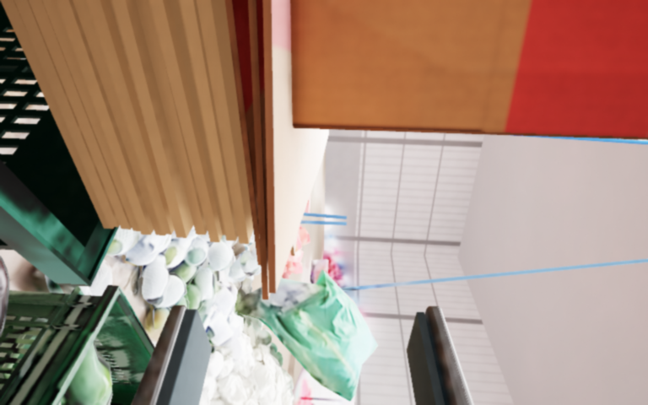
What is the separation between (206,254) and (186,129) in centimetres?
166.1

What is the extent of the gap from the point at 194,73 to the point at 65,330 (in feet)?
2.580

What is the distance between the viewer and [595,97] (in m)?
0.188

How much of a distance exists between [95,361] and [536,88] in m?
1.075

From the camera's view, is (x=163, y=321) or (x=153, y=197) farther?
(x=163, y=321)

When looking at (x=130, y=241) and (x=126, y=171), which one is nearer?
(x=126, y=171)

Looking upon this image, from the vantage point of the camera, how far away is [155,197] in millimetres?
269

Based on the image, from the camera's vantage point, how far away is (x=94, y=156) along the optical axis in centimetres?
25.6

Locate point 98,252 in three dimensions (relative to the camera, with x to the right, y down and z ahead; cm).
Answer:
(-17.1, 3.8, 29.6)

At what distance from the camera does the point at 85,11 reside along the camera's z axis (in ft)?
0.659

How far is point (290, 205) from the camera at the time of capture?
0.217m

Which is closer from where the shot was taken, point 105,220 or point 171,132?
point 171,132

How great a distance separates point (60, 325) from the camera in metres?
0.768

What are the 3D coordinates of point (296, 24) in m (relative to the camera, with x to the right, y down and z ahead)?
(-0.013, -0.084, 0.184)

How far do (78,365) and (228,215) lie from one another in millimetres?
660

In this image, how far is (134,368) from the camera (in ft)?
3.456

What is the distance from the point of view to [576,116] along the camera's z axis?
7.55 inches
